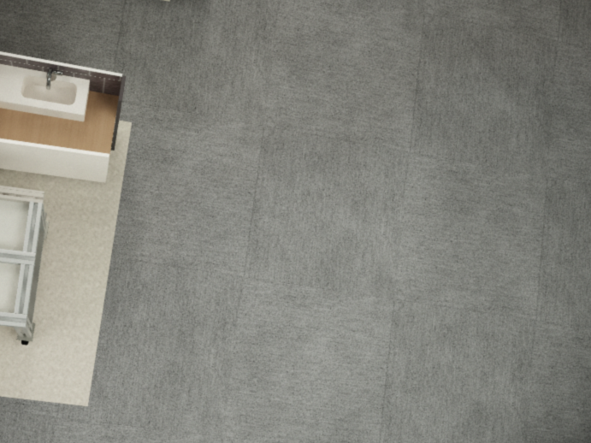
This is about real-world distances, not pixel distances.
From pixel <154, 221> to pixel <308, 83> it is 0.83 m.
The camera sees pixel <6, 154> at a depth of 3.69 m.
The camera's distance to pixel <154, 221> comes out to 4.02 m.
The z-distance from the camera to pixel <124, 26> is 4.13 m.
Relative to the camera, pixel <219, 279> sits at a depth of 4.04 m.
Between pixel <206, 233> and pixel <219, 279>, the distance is 0.18 m.
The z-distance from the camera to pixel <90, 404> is 3.86 m.
